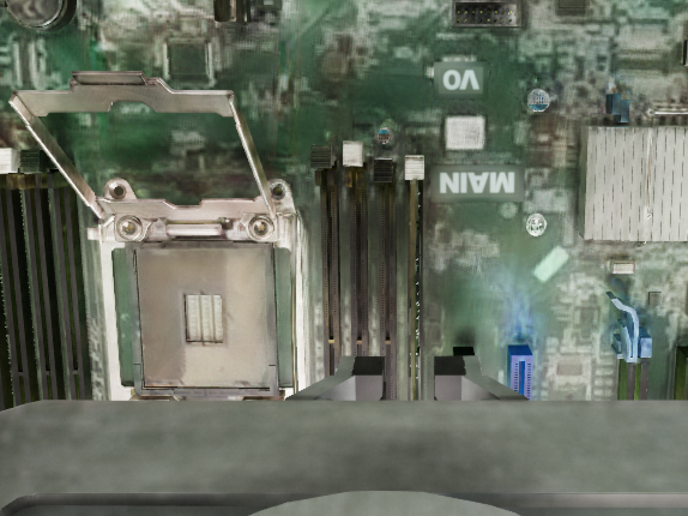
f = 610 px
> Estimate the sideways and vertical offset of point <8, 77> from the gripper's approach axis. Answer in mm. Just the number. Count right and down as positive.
[-140, -98]
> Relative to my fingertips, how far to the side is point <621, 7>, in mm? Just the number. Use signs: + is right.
72
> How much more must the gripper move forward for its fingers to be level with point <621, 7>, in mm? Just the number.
23
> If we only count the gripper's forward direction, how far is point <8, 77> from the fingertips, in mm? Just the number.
24
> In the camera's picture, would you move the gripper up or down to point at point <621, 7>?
up
